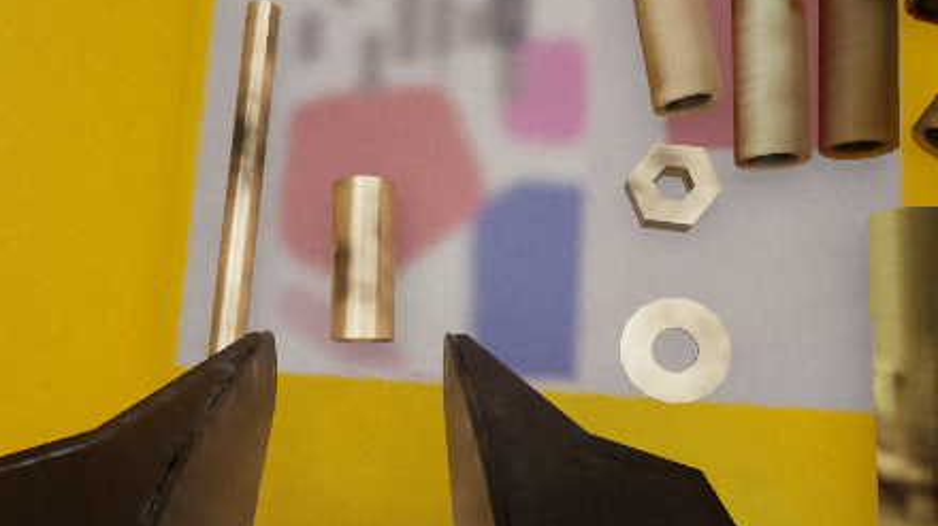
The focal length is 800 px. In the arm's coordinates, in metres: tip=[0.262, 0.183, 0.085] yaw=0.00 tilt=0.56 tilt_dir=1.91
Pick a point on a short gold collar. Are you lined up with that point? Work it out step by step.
Short gold collar: at (361, 288)
Going straight down, the gripper lands at: (408, 368)
Offset right in the image ≈ -0.004 m
Offset up in the image ≈ 0.009 m
Image right, in the arm's axes = (cos(yaw), sin(yaw)) = (cos(0.00), sin(0.00)) = (1.000, 0.000)
Image up, in the arm's axes = (-sin(yaw), cos(yaw)) = (0.000, 1.000)
Move = offset right * image right + offset up * image up = -0.004 * (1.000, 0.000) + 0.009 * (0.000, 1.000) = (-0.004, 0.009) m
Target = tip + move = (0.262, 0.183) + (-0.004, 0.009) = (0.258, 0.192) m
Distance to move = sqrt((-0.004)^2 + 0.009^2) = 0.010 m
Lined up (within 0.02 m)? 0.010 < 0.02, so yes
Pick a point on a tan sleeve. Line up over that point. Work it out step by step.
Tan sleeve: at (672, 67)
Going straight down, the gripper lands at: (408, 368)
Offset right in the image ≈ 0.034 m
Offset up in the image ≈ 0.035 m
Image right, in the arm's axes = (cos(yaw), sin(yaw)) = (cos(0.00), sin(0.00)) = (1.000, 0.000)
Image up, in the arm's axes = (-sin(yaw), cos(yaw)) = (0.000, 1.000)
Move = offset right * image right + offset up * image up = 0.034 * (1.000, 0.000) + 0.035 * (0.000, 1.000) = (0.034, 0.035) m
Target = tip + move = (0.262, 0.183) + (0.034, 0.035) = (0.296, 0.218) m
Distance to move = sqrt(0.034^2 + 0.035^2) = 0.049 m
Lined up before the move (within 0.02 m)? 0.049 >= 0.02, so no
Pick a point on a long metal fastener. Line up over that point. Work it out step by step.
Long metal fastener: at (244, 199)
Going straight down, the gripper lands at: (408, 368)
Offset right in the image ≈ -0.022 m
Offset up in the image ≈ 0.023 m
Image right, in the arm's axes = (cos(yaw), sin(yaw)) = (cos(0.00), sin(0.00)) = (1.000, 0.000)
Image up, in the arm's axes = (-sin(yaw), cos(yaw)) = (0.000, 1.000)
Move = offset right * image right + offset up * image up = -0.022 * (1.000, 0.000) + 0.023 * (0.000, 1.000) = (-0.022, 0.023) m
Target = tip + move = (0.262, 0.183) + (-0.022, 0.023) = (0.240, 0.206) m
Distance to move = sqrt((-0.022)^2 + 0.023^2) = 0.032 m
Lined up before the move (within 0.02 m)? 0.032 >= 0.02, so no
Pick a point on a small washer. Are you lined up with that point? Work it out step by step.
Small washer: at (644, 377)
Going straight down, the gripper lands at: (408, 368)
Offset right in the image ≈ 0.030 m
Offset up in the image ≈ -0.002 m
Image right, in the arm's axes = (cos(yaw), sin(yaw)) = (cos(0.00), sin(0.00)) = (1.000, 0.000)
Image up, in the arm's axes = (-sin(yaw), cos(yaw)) = (0.000, 1.000)
Move = offset right * image right + offset up * image up = 0.030 * (1.000, 0.000) + (-0.002) * (0.000, 1.000) = (0.030, -0.002) m
Target = tip + move = (0.262, 0.183) + (0.030, -0.002) = (0.292, 0.181) m
Distance to move = sqrt(0.030^2 + (-0.002)^2) = 0.030 m
Lined up (within 0.02 m)? 0.030 >= 0.02, so no
